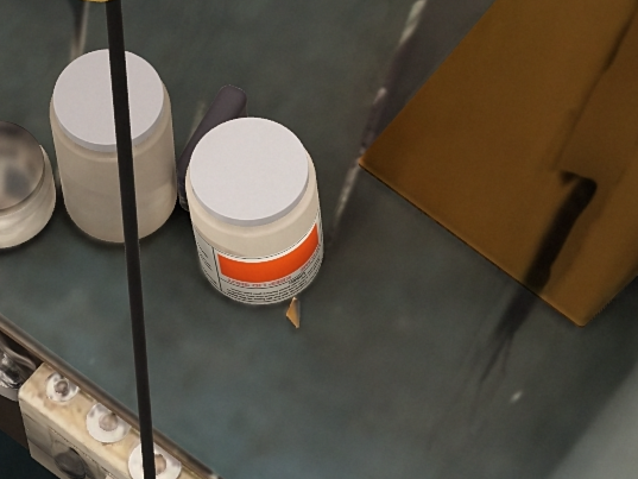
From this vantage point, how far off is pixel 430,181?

5.9 feet.

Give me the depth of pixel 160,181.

5.6 feet.

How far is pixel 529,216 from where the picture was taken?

5.8 feet.

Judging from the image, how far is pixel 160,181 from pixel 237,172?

0.3 feet.

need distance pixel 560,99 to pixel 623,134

0.2 feet.

